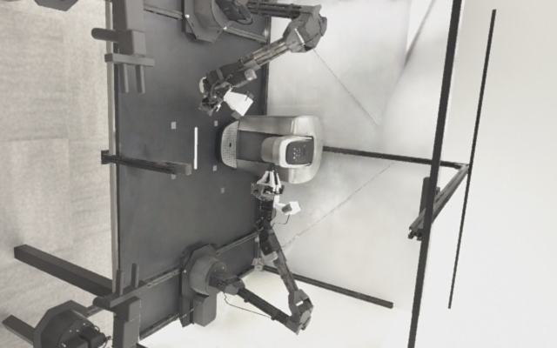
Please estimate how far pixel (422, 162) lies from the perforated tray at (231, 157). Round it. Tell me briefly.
Roughly 0.7 m in a straight line.
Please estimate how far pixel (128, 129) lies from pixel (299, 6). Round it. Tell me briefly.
Roughly 0.6 m in a straight line.
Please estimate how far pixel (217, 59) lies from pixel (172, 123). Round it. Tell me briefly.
Roughly 0.3 m in a straight line.
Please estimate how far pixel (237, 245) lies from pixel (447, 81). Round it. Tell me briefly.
Roughly 1.3 m in a straight line.
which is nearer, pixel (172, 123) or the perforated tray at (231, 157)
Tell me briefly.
Should be pixel (172, 123).
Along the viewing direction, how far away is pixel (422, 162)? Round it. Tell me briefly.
1.4 m from the camera.
